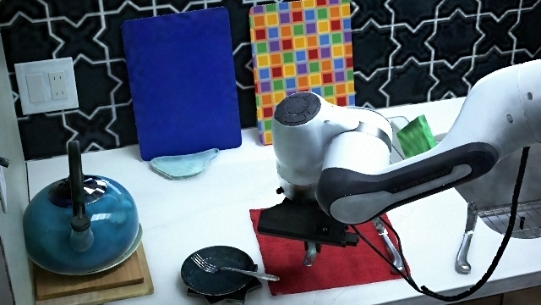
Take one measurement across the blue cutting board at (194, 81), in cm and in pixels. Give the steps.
Physical size ≈ 22.7 cm
Opposite edges: (131, 91), (234, 76)
Apparent size = √((234 − 131)² + (91 − 76)²) = 104 px
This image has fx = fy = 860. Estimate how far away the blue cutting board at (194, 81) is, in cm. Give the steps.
Distance from the camera = focal length × physical size ÷ apparent size = 860 × 22.7 ÷ 104 = 187.7 cm
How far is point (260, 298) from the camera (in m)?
1.488
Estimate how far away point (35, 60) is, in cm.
177.7
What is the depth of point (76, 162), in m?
1.426
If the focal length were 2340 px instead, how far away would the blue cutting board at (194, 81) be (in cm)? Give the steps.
Distance from the camera = focal length × physical size ÷ apparent size = 2340 × 22.7 ÷ 104 = 510.8 cm
